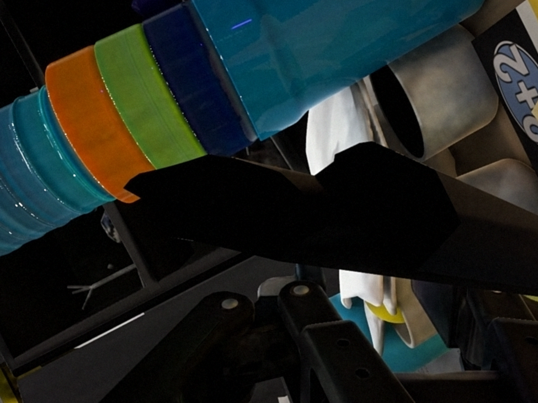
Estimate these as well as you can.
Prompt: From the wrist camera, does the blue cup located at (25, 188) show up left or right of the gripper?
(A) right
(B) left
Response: B

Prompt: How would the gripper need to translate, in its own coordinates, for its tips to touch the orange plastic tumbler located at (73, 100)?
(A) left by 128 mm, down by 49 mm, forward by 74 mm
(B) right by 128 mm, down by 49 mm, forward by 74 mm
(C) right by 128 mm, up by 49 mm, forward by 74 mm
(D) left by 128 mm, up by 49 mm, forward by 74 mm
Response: D

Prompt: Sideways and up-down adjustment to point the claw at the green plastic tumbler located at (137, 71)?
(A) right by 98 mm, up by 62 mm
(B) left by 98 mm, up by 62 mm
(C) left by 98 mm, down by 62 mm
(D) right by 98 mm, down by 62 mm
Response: B

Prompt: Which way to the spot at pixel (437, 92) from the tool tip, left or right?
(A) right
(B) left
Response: A

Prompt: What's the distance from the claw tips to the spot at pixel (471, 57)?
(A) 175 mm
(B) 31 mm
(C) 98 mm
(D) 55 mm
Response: A

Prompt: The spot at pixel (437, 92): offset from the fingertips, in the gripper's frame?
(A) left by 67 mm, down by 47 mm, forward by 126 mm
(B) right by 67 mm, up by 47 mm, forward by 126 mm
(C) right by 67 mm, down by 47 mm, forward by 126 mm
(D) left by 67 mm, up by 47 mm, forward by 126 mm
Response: B

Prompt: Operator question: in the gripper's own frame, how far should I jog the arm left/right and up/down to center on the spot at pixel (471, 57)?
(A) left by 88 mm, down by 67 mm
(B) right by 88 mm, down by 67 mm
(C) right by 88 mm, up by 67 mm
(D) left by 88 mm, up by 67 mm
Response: C

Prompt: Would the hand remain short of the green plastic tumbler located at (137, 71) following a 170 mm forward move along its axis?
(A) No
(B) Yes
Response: A

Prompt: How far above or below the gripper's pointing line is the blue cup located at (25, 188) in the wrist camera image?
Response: Up by 5 mm

